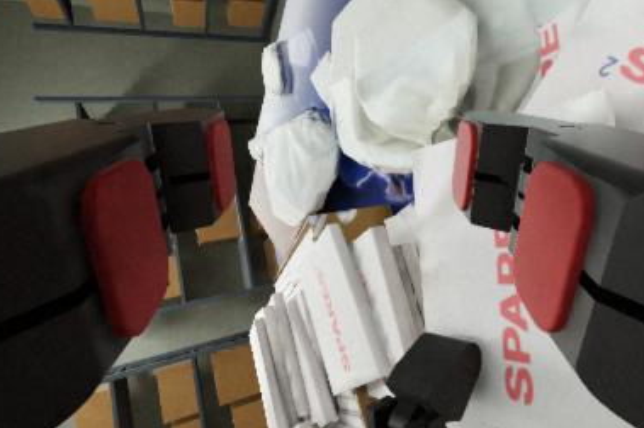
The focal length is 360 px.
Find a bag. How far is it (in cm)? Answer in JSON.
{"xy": [294, 185], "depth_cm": 72.8}
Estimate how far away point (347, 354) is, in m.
0.459
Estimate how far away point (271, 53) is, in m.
1.073
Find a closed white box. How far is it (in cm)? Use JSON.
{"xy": [328, 282], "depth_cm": 49.1}
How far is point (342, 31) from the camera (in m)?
0.561
